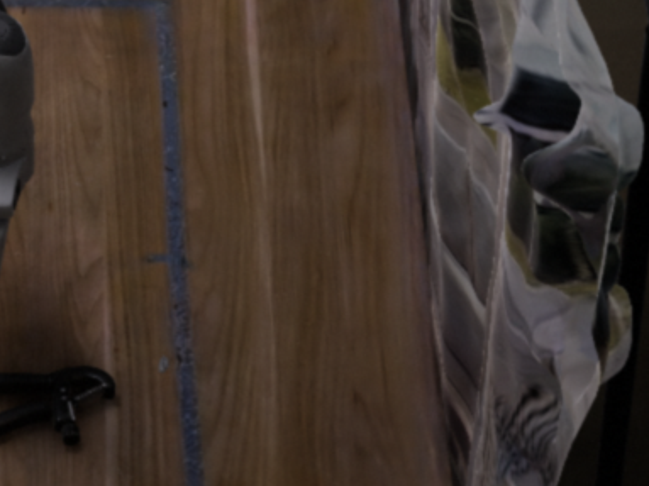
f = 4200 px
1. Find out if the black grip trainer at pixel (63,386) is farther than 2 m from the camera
Yes.
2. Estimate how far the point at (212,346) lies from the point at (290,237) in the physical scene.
0.19 m.
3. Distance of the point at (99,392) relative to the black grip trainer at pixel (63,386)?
0.04 m.
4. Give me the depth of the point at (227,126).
4.69 m.
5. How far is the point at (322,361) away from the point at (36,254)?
0.34 m.
